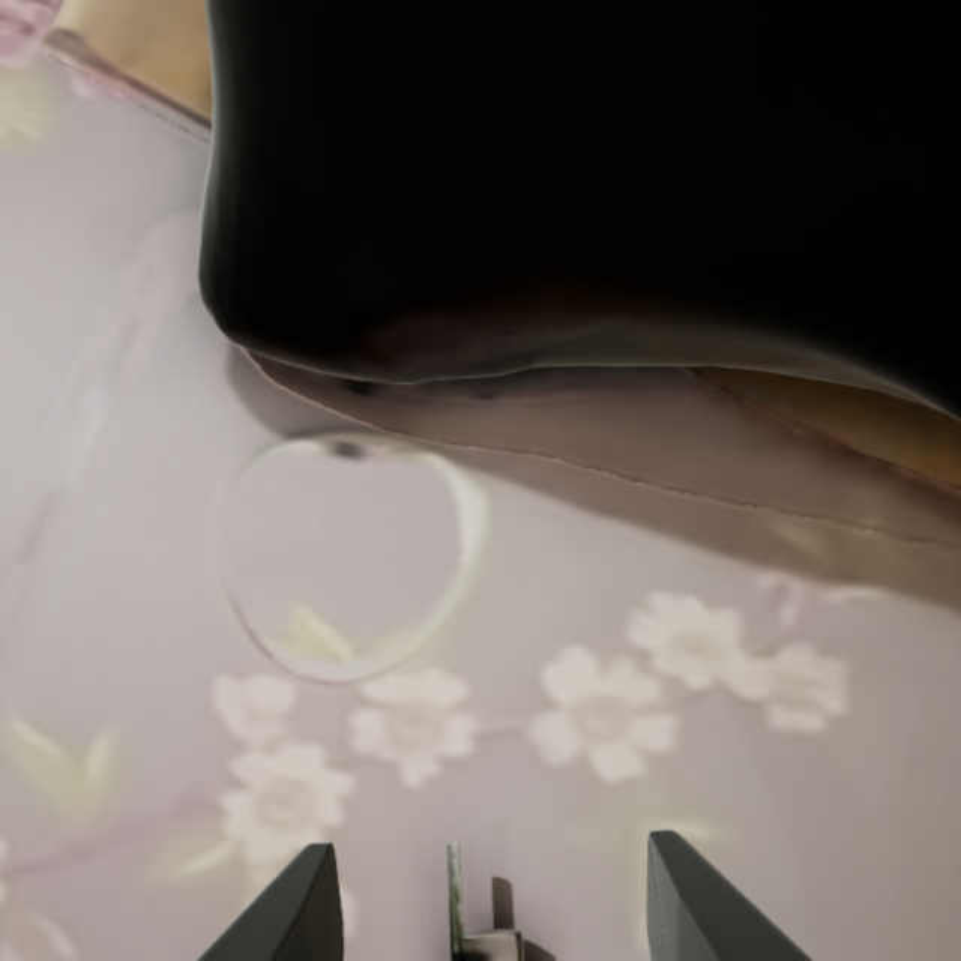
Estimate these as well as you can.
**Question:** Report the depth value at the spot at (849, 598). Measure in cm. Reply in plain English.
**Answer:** The spot at (849, 598) lies at roughly 20.8 centimetres from the camera.

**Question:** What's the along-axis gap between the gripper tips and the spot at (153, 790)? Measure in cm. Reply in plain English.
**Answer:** The approach depth from the fingertips to the spot at (153, 790) is about 7.5 centimetres.

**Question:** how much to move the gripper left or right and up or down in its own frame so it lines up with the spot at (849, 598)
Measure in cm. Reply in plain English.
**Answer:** The alignment correction needed for the spot at (849, 598) in the gripper's frame is 7.8 centimetres to the right and 1.6 centimetres down.

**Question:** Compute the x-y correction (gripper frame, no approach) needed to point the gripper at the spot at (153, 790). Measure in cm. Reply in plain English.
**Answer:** To center the spot at (153, 790) on the tool axis, the gripper moves 6.6 centimetres to the left and 4.6 centimetres down.

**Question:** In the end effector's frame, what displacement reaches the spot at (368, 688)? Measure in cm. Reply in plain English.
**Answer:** The fingertips will meet the spot at (368, 688) after a gripper-frame move of 2.4 centimetres to the left, 3.1 centimetres down and 8.7 centimetres forward.

